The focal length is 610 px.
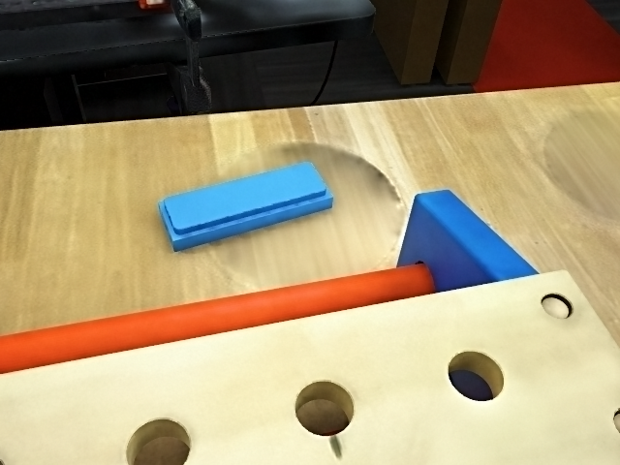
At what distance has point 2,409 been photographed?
5.71 inches

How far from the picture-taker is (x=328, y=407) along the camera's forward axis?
0.280 metres

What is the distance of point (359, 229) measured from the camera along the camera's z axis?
1.164 feet

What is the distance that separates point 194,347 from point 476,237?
109 mm

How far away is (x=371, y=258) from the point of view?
0.340 metres

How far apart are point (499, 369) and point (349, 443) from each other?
46 millimetres

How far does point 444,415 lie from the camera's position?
0.493 ft

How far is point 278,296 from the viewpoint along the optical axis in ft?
0.766

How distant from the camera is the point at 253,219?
342 mm

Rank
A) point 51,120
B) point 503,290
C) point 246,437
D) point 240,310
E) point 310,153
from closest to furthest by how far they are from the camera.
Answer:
point 246,437
point 503,290
point 240,310
point 310,153
point 51,120

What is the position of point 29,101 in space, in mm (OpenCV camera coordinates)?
(-247, -115, 539)

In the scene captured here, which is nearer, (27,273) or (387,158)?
(27,273)

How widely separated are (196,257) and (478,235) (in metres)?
0.169

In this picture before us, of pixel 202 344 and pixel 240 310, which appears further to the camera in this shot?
pixel 240 310

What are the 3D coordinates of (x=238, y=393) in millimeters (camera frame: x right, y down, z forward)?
(-18, 40, 151)

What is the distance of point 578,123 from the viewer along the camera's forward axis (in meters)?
0.435

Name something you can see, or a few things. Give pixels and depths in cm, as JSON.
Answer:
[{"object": "blue toy block", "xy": [305, 196], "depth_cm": 35.1}]

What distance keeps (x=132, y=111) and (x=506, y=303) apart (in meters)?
1.581
